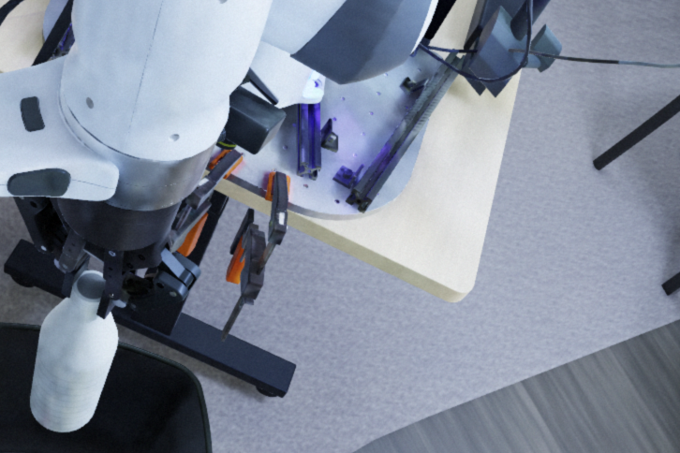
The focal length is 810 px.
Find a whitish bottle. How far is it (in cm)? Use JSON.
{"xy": [74, 328], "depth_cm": 62.7}
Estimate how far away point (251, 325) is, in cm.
170.0
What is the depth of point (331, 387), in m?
1.69
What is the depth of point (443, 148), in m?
1.05
